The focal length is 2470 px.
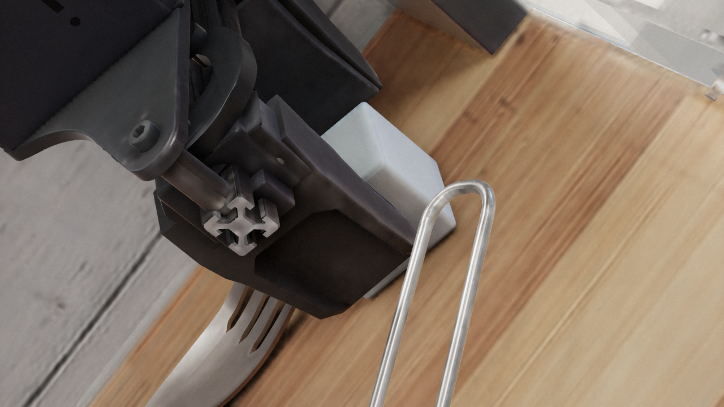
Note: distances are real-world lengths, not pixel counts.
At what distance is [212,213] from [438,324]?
0.212ft

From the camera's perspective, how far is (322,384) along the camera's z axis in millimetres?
494

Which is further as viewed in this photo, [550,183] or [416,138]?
[416,138]

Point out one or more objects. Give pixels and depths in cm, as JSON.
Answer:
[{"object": "silver metal saucepan", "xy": [444, 194], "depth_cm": 44.1}, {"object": "fork", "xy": [215, 365], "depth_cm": 52.2}]

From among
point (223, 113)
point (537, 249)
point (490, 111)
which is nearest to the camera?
point (223, 113)

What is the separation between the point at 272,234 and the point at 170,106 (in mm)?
36

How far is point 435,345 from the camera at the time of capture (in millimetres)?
475

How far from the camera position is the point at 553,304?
1.498ft

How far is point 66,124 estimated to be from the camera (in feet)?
1.481

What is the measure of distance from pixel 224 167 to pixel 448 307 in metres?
0.064

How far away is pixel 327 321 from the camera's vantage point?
50.5 cm

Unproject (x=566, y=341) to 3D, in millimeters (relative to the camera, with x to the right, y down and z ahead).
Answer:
(37, 25, 448)

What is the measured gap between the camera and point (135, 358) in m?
0.550

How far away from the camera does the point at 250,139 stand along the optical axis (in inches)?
17.15

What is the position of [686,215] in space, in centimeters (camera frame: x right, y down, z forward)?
(5.8, 0.2, 44.5)

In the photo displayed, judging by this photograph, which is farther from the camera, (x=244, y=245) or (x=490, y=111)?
(x=490, y=111)

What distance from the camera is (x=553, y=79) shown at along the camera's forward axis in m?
0.498

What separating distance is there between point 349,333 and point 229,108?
3.08 inches
